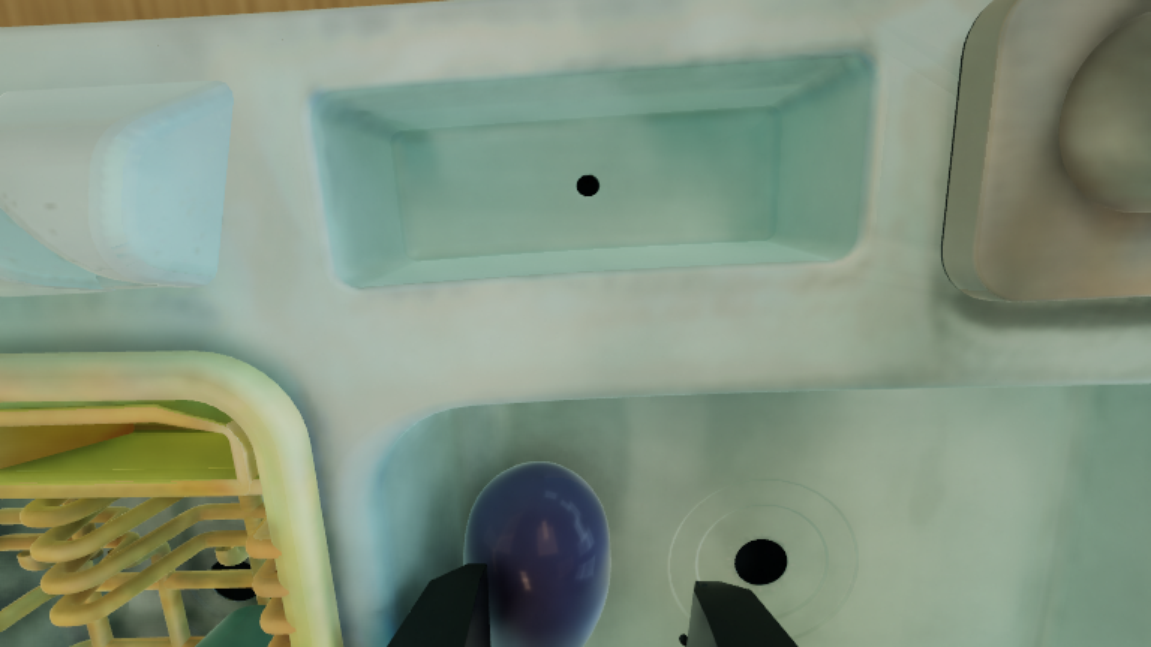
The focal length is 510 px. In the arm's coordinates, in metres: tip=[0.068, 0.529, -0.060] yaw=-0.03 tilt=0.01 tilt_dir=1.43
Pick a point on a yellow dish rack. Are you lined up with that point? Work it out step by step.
Yellow dish rack: at (162, 432)
Spot straight below the gripper: (587, 594)
Error right in the picture ≈ -0.109 m
Error up in the picture ≈ 0.038 m
Picture right, in the arm's axes = (cos(yaw), sin(yaw)) = (cos(-0.03), sin(-0.03)) = (1.000, -0.030)
Picture up, in the arm's axes = (-sin(yaw), cos(yaw)) = (0.030, 1.000)
Move = error right × picture right + error up × picture up = -0.109 × (1.000, -0.030) + 0.038 × (0.030, 1.000) = (-0.108, 0.041) m
Target = tip + move = (0.068, 0.529) + (-0.108, 0.041) = (-0.040, 0.570) m
Distance to move = √((-0.108)² + 0.041²) = 0.116 m
Lined up (within 0.02 m)? 0.116 ≥ 0.02, so no
